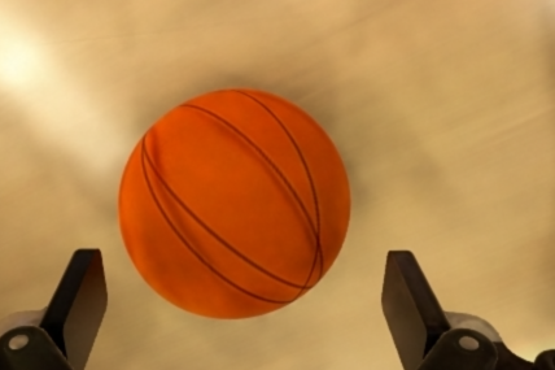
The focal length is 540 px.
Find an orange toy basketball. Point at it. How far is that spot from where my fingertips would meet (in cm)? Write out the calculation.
Where the fingertips would meet: pixel (243, 249), depth ~ 17.6 cm
Orange toy basketball: pixel (212, 192), depth ~ 16.9 cm
Ahead = object depth - fingertip depth = 16.9 - 17.6 = -0.7 cm
Right of the fingertips ~ -1.0 cm
Down from the fingertips ~ -1.8 cm
Straight-line distance = sqrt(ahead**2 + right**2 + down**2) = sqrt((-0.7)**2 + (-1.0)**2 + (-1.8)**2) = 2.2 cm
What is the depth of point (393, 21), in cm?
21.9
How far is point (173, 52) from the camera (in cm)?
22.5
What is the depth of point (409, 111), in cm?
23.7
